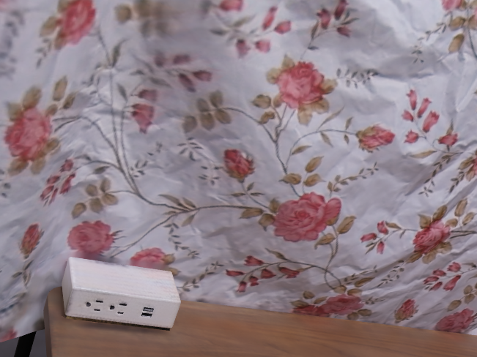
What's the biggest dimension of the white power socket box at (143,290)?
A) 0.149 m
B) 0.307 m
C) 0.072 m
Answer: A
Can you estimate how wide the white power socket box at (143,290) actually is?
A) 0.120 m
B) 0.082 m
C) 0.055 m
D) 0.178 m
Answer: B
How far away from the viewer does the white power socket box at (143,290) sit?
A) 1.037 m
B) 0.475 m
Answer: A
